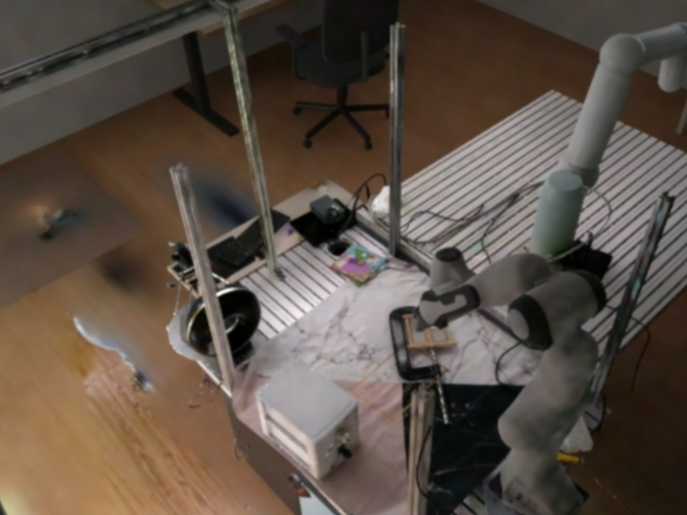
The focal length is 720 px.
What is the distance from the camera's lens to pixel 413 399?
49.62 inches

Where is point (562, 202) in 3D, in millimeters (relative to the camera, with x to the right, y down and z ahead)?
(663, -168, 2175)

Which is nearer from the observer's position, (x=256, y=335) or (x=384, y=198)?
(x=256, y=335)

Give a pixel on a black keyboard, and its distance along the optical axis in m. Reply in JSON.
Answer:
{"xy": [229, 253], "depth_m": 2.646}

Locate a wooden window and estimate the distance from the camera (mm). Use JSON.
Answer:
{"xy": [440, 338], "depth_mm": 2336}

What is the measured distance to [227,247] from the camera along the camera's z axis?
2.672 m

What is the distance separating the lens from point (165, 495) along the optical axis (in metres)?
2.815

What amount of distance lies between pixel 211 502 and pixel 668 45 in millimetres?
2248

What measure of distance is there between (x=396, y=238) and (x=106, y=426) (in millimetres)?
1493

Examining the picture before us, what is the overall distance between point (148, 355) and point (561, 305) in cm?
230.6

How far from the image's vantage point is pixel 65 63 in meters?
1.763

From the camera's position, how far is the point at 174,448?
2958mm

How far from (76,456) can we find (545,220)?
2062 millimetres

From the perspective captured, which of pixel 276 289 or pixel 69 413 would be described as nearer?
pixel 276 289

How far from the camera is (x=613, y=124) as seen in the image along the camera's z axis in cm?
213.4

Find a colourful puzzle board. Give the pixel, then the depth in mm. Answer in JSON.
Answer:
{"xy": [358, 259], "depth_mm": 2606}

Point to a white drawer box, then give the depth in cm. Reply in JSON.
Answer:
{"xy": [324, 440], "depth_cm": 189.9}

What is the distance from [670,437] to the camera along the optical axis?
9.482 ft

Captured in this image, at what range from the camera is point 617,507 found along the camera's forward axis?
8.830ft

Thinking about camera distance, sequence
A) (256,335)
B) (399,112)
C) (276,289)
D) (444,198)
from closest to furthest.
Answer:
(399,112) < (256,335) < (276,289) < (444,198)

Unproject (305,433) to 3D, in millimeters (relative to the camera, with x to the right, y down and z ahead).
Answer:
(-98, 459, 1891)
